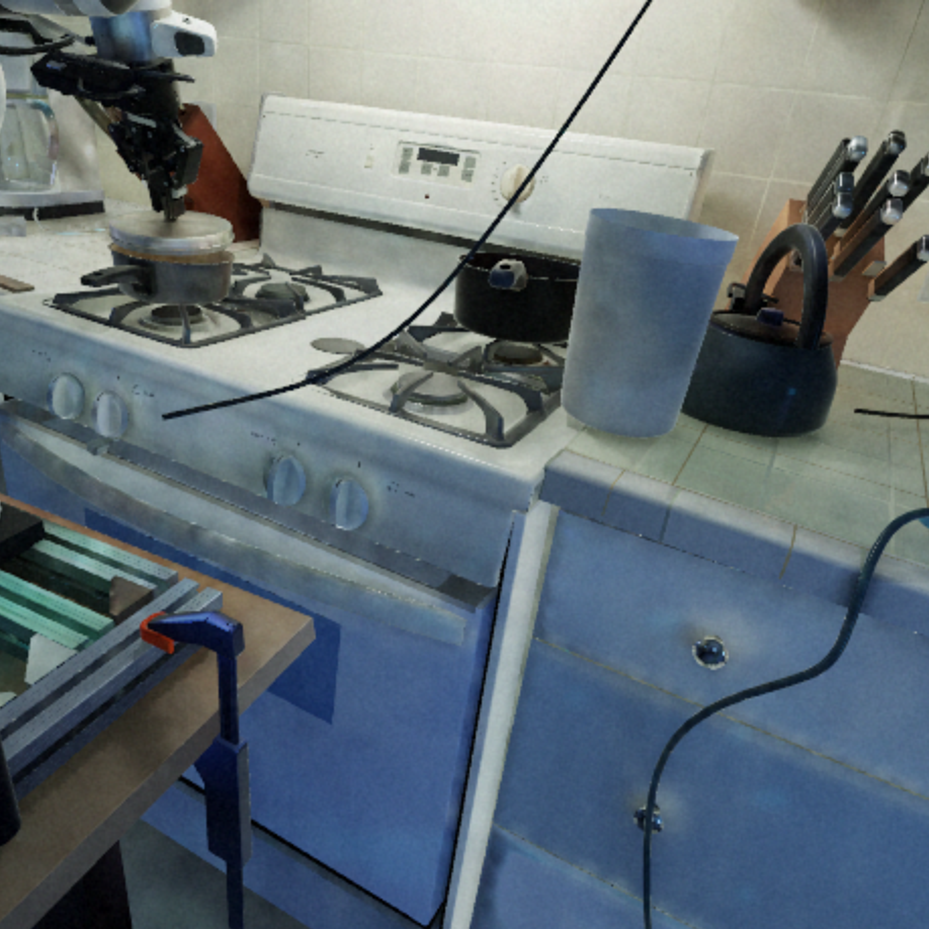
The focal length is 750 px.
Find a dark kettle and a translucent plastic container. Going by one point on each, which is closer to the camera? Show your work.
Dark kettle: pixel (749, 373), depth: about 77.7 cm
Translucent plastic container: pixel (630, 288), depth: about 68.5 cm
Depths: 68.5 < 77.7
Closer to the camera: translucent plastic container
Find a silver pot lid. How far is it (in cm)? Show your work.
Position in the image: (134, 225)
Edge pixels: (109, 222), (230, 222)
Size in pixels = 230 - 109 = 121 px
True size: about 15.0 cm
Depth = focal length * true size / size in pixels = 750 * 15.0 / 121 = 93.0 cm
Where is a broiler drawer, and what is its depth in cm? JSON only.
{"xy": [320, 887], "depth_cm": 102.9}
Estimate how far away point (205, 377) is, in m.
0.808
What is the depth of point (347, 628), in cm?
82.0
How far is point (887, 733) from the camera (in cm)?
65.1
